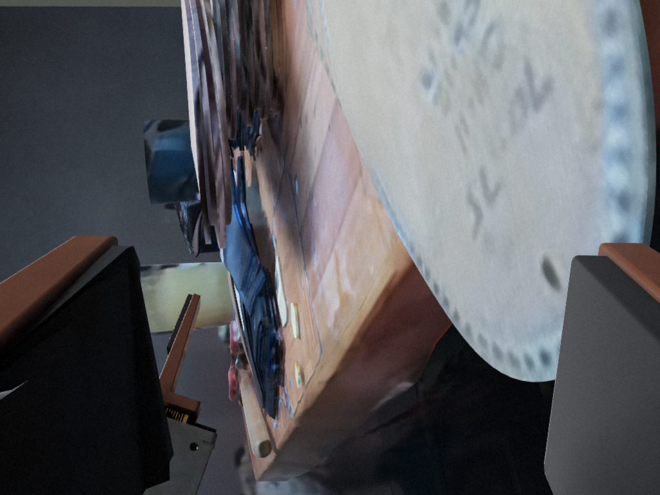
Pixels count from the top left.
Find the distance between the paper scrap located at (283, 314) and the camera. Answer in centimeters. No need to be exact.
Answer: The paper scrap located at (283, 314) sits about 54 cm away.
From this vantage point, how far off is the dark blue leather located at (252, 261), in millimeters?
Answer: The camera is 577 mm from the dark blue leather located at (252, 261).
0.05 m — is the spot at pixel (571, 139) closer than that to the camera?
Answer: No
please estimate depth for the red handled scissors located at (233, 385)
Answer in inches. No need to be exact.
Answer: It's 36 in away.
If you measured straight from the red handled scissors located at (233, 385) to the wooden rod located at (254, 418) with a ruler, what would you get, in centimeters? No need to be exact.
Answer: They're about 13 cm apart.
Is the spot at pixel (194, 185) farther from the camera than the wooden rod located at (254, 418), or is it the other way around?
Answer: The spot at pixel (194, 185) is more distant.
